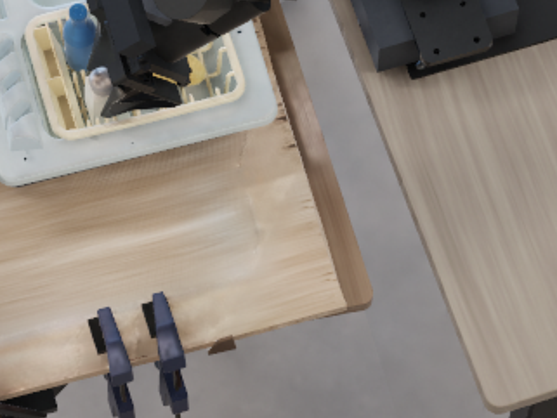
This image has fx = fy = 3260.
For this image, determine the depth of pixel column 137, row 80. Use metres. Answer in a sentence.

In camera coordinates, pixel column 137, row 80 has a depth of 2.87 m.

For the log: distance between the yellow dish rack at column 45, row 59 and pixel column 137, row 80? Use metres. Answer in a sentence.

A string stretched from the yellow dish rack at column 45, row 59 to pixel column 137, row 80 would measure 0.20 m.

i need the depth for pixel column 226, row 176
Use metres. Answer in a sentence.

From the viewpoint of this photo, pixel column 226, row 176 is 3.06 m away.

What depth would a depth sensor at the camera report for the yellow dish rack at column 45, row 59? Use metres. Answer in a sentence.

From the lens, the yellow dish rack at column 45, row 59 is about 3.04 m away.

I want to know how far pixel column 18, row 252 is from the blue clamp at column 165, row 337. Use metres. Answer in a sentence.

Going straight from pixel column 18, row 252 to the blue clamp at column 165, row 337 covers 0.18 m.

